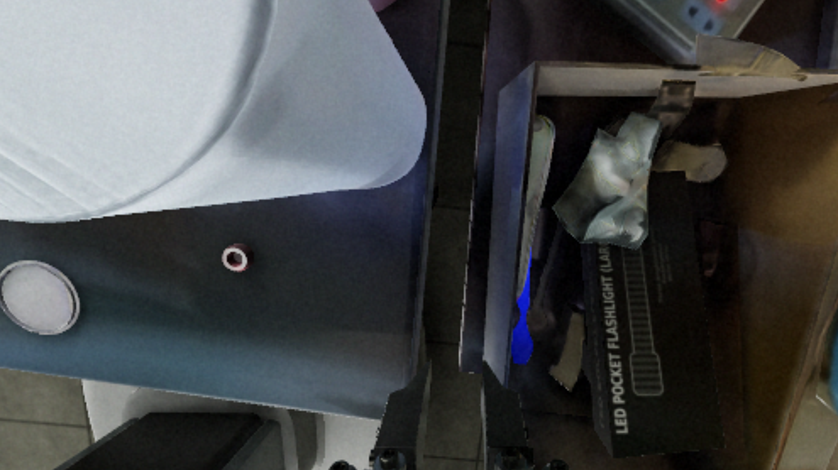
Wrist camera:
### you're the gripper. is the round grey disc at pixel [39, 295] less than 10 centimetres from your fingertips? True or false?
False.

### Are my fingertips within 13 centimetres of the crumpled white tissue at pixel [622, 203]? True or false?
False.

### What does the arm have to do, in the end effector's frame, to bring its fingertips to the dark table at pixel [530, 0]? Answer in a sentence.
Move 5.9 centimetres to the right, 21.5 centimetres up and 19.0 centimetres forward.

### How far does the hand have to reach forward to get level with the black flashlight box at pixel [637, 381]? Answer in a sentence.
Projected onto the approach axis, the distance from the fingertips to the black flashlight box at pixel [637, 381] comes to 7.6 centimetres.

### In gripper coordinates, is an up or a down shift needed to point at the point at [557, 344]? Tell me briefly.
Shift down.

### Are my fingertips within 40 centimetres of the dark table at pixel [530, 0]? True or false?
True.

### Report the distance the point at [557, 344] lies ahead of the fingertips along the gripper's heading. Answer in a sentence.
The fingertips would come level with the point at [557, 344] after a forward move of 17.5 centimetres.

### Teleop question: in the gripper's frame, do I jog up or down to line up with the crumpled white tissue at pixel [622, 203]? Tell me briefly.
It's up in the gripper's frame.

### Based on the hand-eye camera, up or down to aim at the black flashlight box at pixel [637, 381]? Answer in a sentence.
Pointing the TCP at the black flashlight box at pixel [637, 381] means moving it in the image down.

